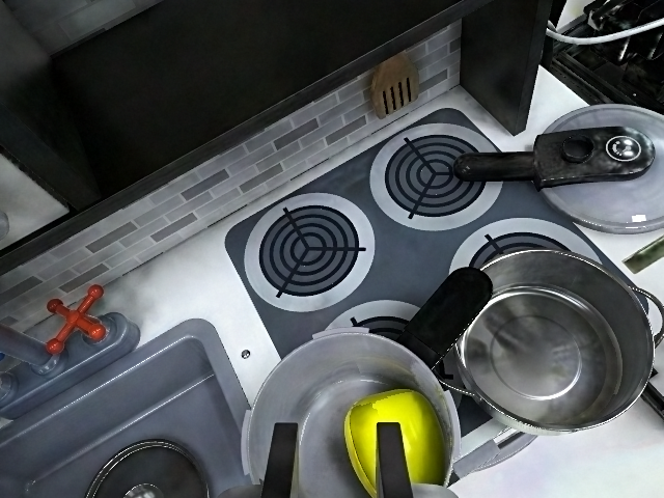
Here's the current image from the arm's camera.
The pan lid seen at [587, 160] appears at a camera distance of 41.2 centimetres.
From the wooden spatula seen at [398, 75] to the silver metal pot seen at [575, 347] it is 25.8 centimetres.
Measured from the camera, point [406, 190] sits behind the silver metal pot seen at [575, 347] by 9.2 centimetres.
Depth-wise, of point [171, 30] and the wooden spatula seen at [398, 75], the nearer is point [171, 30].
Point [548, 395] and the pan lid seen at [587, 160] are 19.1 centimetres apart.
Point [513, 374] sits 36.8 centimetres from the camera.
